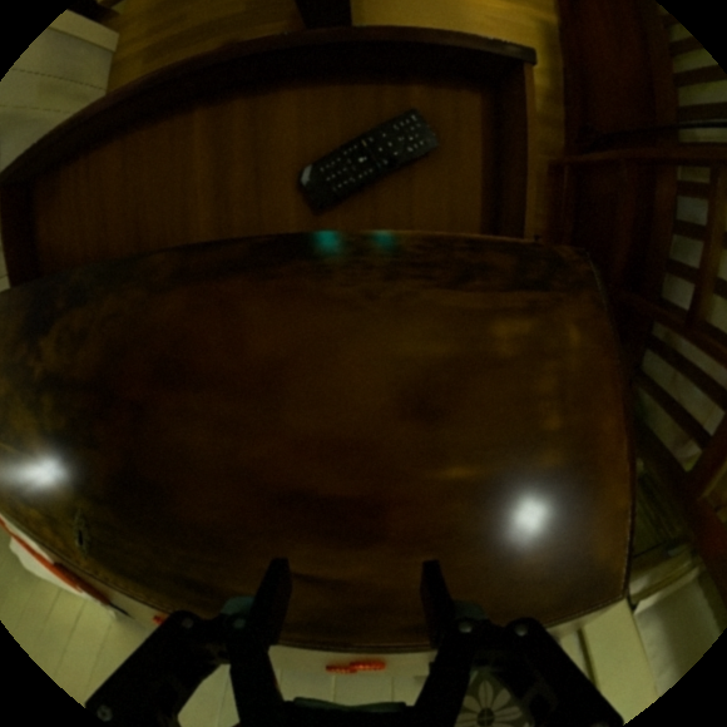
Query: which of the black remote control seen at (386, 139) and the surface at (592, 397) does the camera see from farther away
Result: black remote control seen at (386, 139)
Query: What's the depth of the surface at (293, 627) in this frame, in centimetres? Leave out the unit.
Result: 16.4
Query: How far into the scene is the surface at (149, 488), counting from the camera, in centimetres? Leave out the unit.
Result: 19.4
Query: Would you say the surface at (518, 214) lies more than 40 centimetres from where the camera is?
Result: Nope.
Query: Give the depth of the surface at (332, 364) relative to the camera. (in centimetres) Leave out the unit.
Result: 21.9
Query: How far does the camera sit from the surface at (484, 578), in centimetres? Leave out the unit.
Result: 17.1
